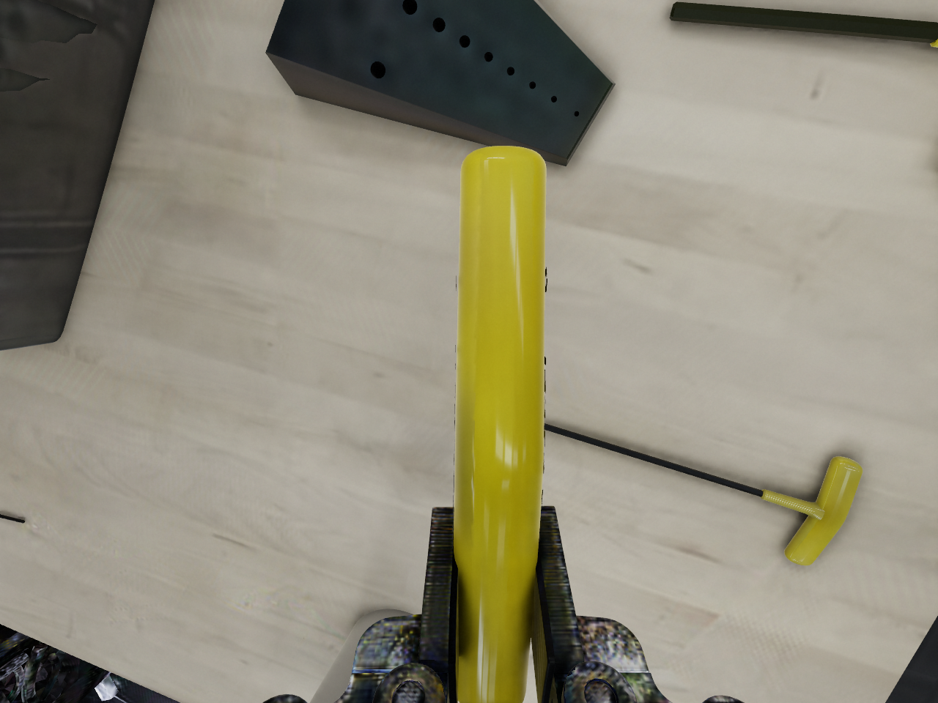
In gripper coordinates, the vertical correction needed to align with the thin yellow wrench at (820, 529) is 15.8 centimeters down.
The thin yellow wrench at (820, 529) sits 30.7 centimeters from the gripper's fingertips.
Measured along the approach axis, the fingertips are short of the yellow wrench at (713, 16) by 24.3 centimeters.
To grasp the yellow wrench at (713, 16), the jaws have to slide right.
